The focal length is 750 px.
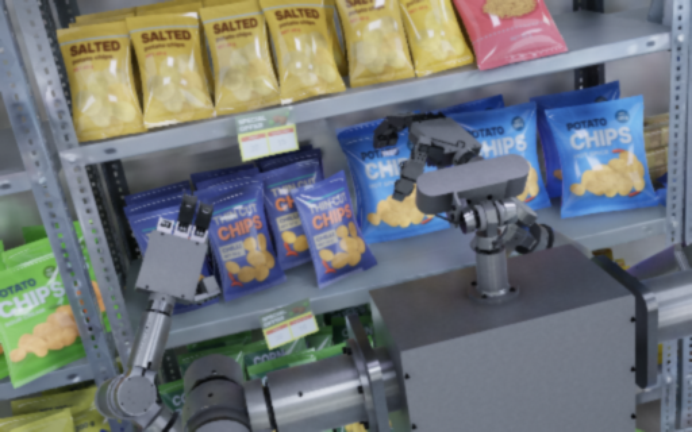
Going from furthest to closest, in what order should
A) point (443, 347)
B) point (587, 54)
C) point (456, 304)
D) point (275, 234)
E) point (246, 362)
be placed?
point (246, 362) > point (275, 234) > point (587, 54) > point (456, 304) > point (443, 347)

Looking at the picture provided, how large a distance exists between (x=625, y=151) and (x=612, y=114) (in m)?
0.087

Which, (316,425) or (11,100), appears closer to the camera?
(316,425)

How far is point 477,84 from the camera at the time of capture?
133.9 centimetres

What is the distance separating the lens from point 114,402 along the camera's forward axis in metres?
1.154

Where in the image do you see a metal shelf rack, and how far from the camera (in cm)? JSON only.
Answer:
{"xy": [7, 42], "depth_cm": 115.6}

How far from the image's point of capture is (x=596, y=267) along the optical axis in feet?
3.402

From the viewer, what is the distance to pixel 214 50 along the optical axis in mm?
1294

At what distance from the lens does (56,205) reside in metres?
1.257

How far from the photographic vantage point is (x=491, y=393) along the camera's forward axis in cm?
96.6

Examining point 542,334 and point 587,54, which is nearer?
point 542,334

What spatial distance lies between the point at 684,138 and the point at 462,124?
0.439 meters

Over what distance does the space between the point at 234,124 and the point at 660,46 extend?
0.796 metres

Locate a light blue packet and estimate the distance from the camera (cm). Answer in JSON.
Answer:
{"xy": [587, 168], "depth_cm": 156.2}

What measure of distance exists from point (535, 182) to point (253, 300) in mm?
662

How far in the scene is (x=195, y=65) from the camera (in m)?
1.284

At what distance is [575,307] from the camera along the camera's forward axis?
0.953m

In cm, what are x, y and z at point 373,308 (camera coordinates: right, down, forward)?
(3.9, 13.1, 105.8)

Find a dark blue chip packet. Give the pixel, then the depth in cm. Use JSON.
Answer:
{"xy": [326, 235], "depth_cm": 144.8}

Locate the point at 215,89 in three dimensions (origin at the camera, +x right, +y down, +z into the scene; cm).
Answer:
(-22.5, -21.8, 129.0)

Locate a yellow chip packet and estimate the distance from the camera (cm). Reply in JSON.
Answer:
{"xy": [231, 47], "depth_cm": 128.8}
